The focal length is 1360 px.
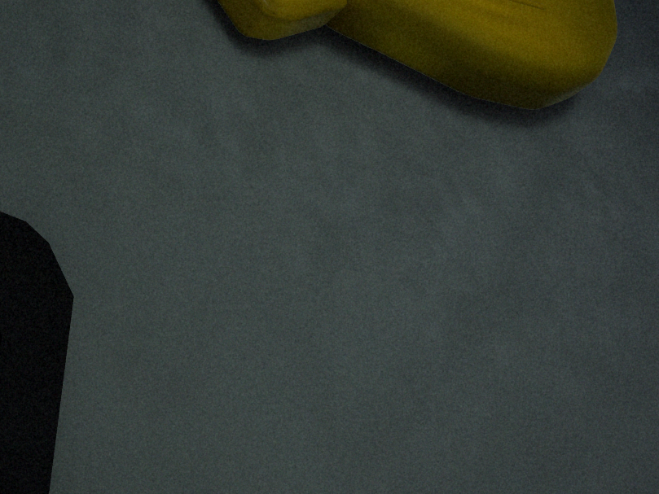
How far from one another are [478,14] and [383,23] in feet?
0.078

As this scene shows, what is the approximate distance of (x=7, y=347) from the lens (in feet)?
0.432

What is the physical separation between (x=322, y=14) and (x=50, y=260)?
0.120 metres

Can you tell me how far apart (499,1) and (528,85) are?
0.018 m

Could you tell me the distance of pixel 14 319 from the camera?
133 millimetres

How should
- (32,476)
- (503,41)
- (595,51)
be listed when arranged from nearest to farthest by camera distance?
(32,476)
(503,41)
(595,51)

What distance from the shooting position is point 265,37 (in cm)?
24.4

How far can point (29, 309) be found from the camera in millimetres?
135

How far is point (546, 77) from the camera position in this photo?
0.278m

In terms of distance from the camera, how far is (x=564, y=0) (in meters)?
0.293

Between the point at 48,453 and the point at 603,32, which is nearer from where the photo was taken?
the point at 48,453

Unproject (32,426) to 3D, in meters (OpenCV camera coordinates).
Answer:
(-0.028, 0.017, 0.130)

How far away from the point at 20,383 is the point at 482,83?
160 millimetres

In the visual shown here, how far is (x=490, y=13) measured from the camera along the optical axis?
10.71 inches

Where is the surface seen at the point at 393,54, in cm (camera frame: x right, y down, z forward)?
(1.3, -3.7, 26.4)

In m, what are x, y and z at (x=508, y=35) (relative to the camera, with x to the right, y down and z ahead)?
(0.036, -0.043, 0.273)

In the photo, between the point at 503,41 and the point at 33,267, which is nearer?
the point at 33,267

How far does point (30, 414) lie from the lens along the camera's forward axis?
130 millimetres

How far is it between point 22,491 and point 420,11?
155 mm

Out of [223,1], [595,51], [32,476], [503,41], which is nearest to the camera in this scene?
[32,476]

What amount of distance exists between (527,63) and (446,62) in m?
0.019

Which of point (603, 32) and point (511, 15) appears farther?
point (603, 32)

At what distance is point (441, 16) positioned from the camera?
26.1cm
